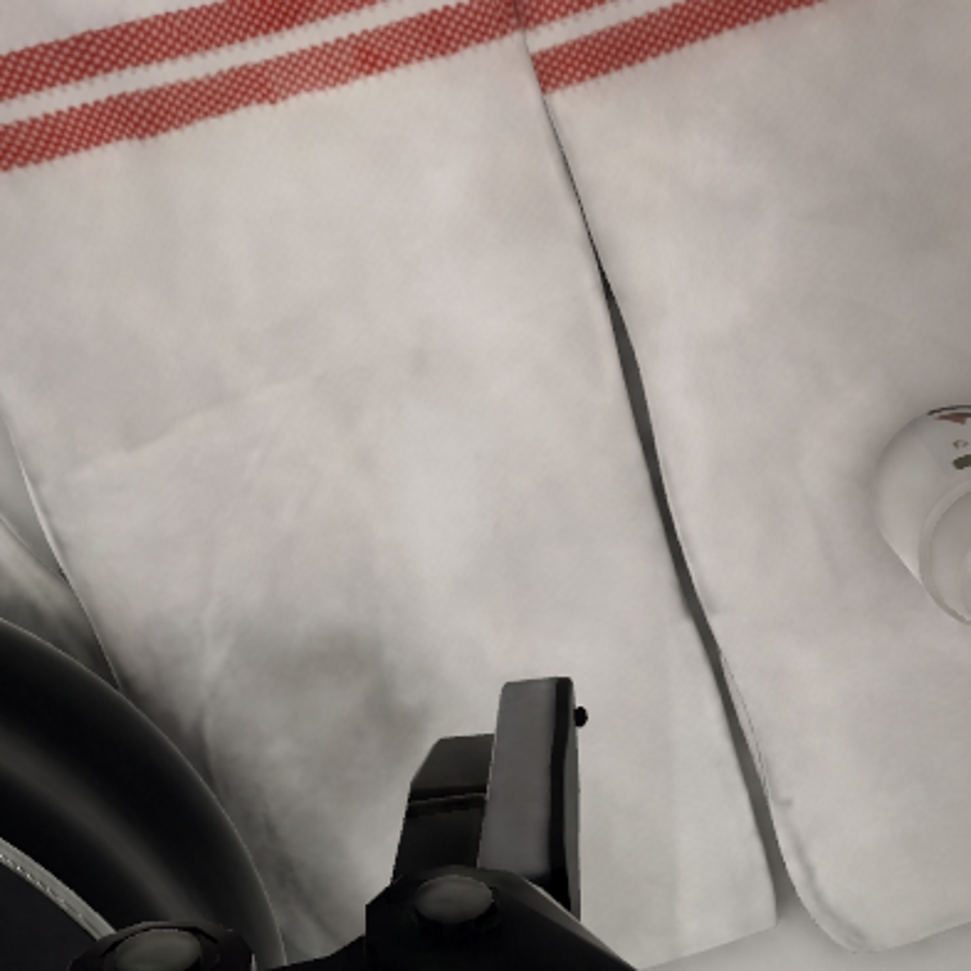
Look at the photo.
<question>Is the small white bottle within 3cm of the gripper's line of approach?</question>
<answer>no</answer>
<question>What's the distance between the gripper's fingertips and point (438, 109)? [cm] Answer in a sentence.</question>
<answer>The distance separating point (438, 109) from the fingertips is 26.0cm.</answer>
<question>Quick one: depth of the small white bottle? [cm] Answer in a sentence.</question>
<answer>The small white bottle lies at roughly 36.9cm from the camera.</answer>
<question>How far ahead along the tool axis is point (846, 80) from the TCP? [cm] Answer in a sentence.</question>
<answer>The approach depth from the fingertips to point (846, 80) is about 24.8cm.</answer>
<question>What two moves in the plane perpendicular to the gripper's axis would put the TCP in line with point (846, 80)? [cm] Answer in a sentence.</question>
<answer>To line the gripper up with point (846, 80) in its own frame, it should move 2.2cm right and 4.0cm up.</answer>
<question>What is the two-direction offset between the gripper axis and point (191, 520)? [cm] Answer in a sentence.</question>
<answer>To center point (191, 520) on the tool axis, the gripper moves 13.2cm left and 6.4cm down.</answer>
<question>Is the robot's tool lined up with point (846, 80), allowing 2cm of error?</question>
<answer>no</answer>
